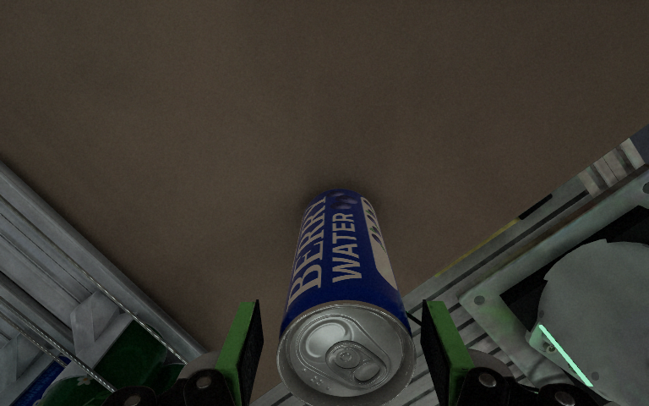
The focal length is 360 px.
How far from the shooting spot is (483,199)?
9.85 inches

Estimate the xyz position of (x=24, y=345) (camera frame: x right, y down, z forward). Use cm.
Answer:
(-23.1, 10.9, 27.6)

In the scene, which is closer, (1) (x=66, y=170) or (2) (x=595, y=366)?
(1) (x=66, y=170)

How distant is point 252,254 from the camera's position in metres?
0.269

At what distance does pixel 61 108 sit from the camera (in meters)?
0.235

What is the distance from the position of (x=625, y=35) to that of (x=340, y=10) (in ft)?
0.557

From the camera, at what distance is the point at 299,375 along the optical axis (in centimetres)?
13.9

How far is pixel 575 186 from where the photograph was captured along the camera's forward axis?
1.268ft

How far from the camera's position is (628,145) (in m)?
0.371

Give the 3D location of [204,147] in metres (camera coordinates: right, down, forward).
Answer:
(-0.081, -0.037, 0.242)

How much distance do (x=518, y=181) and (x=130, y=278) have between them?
29.4 centimetres

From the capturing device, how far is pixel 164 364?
0.965 ft

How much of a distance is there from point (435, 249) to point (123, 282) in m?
0.233

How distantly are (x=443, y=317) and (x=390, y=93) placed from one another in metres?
0.145

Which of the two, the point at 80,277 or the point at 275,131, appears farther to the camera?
the point at 80,277

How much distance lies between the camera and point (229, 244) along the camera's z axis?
0.266 metres

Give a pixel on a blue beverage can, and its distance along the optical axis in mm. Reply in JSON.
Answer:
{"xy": [372, 342], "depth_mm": 133}

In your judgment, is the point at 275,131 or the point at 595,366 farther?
the point at 595,366
